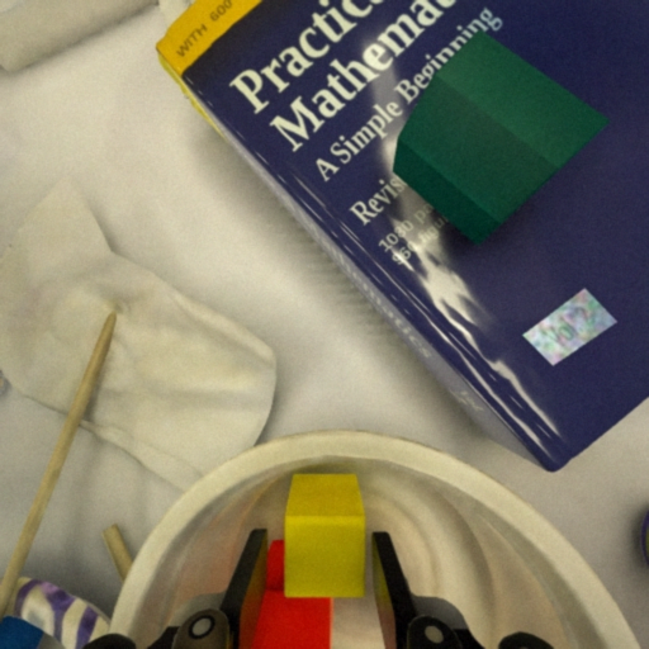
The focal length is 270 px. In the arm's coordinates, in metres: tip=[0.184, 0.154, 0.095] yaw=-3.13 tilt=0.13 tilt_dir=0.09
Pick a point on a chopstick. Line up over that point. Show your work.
Chopstick: pixel (27, 538)
Spot straight below the gripper: (327, 520)
Gap right in the picture: about -0.129 m
Gap up in the picture: about -0.002 m
Picture right, in the arm's axes = (cos(yaw), sin(yaw)) = (cos(-3.13), sin(-3.13)) = (-1.000, -0.012)
Picture up, in the arm's axes = (-sin(yaw), cos(yaw)) = (0.012, -1.000)
Move = gap right * picture right + gap up * picture up = -0.129 * (-1.000, -0.012) + (-0.002) * (0.012, -1.000) = (0.129, 0.004) m
Target = tip + move = (0.184, 0.154) + (0.129, 0.004) = (0.313, 0.158) m
Distance to move = sqrt(0.129^2 + 0.004^2) = 0.129 m
Lined up already (within 0.02 m)? 0.129 >= 0.02, so no
